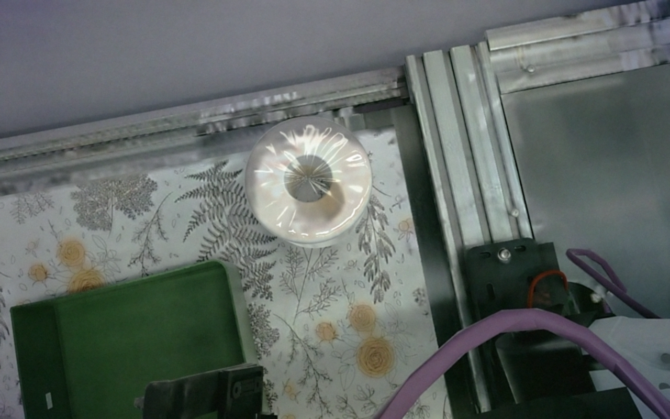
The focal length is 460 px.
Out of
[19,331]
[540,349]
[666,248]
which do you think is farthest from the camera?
[666,248]

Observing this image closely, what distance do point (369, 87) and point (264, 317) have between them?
28.0cm

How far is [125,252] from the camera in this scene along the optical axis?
1.587ft

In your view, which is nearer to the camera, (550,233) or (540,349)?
(540,349)

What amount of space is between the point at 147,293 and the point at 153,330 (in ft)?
0.127

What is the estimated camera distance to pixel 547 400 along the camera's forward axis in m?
0.214

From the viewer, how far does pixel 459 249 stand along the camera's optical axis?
0.483 metres

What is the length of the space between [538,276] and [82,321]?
452 mm

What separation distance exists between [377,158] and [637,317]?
0.307 meters

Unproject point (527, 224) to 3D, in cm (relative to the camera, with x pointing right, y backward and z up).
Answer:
(19.9, -48.0, -1.5)

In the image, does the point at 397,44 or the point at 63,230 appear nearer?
the point at 63,230

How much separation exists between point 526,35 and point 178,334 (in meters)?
0.485

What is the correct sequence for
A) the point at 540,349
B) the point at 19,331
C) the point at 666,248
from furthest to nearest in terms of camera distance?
the point at 666,248 > the point at 19,331 > the point at 540,349

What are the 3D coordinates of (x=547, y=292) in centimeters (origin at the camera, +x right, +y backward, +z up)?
(20.3, -44.4, -7.9)

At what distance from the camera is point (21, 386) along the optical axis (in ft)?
1.344

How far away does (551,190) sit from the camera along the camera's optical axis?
1.585 feet

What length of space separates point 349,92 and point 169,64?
0.196m

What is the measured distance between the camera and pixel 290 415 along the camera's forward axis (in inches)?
18.21

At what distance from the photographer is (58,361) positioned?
46.2 cm

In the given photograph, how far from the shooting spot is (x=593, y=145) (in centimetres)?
48.8

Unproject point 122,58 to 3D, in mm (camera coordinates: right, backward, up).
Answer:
(-206, -450, 147)

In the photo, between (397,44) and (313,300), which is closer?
(313,300)

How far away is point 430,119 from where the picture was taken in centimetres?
50.0
